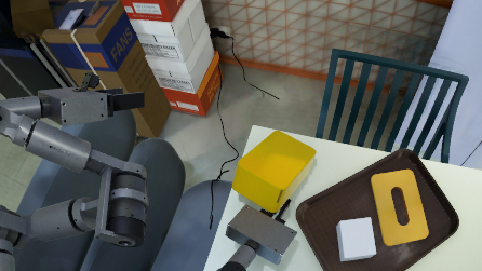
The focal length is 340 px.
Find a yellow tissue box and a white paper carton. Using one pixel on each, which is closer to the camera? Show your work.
Yellow tissue box: at (282, 163), depth ~ 82.6 cm
White paper carton: at (189, 15), depth ~ 150.9 cm
Depths: 82.6 < 150.9
Answer: yellow tissue box
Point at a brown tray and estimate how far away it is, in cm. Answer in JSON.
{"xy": [310, 214], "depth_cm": 87.4}
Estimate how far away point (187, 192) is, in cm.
124.6
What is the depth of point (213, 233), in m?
1.142
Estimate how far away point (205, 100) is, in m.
1.919
